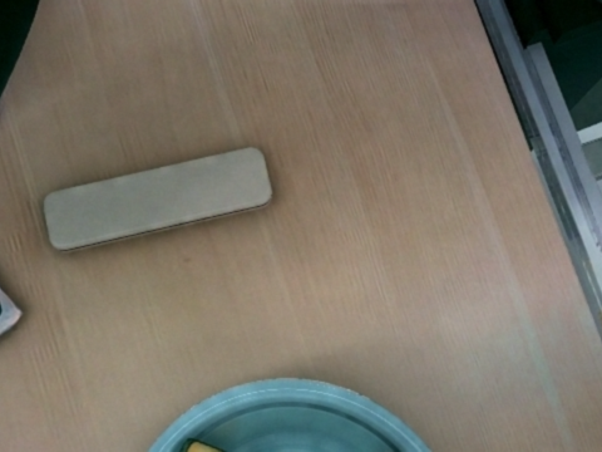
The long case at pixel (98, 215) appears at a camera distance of 718 mm.
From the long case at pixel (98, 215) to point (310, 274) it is 166 mm.
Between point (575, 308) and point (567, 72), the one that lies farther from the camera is point (567, 72).
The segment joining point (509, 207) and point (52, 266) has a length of 355 mm.
